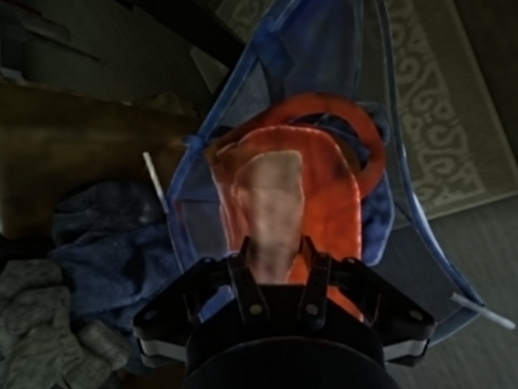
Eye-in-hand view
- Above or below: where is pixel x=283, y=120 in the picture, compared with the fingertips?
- In the picture, pixel x=283, y=120 is above the fingertips.
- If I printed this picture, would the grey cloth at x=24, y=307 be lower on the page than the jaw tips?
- Yes.
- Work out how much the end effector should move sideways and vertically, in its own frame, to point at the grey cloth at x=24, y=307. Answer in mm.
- Move the gripper 375 millimetres left and 128 millimetres down.
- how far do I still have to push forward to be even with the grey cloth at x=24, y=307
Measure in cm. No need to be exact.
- It's 4 centimetres.
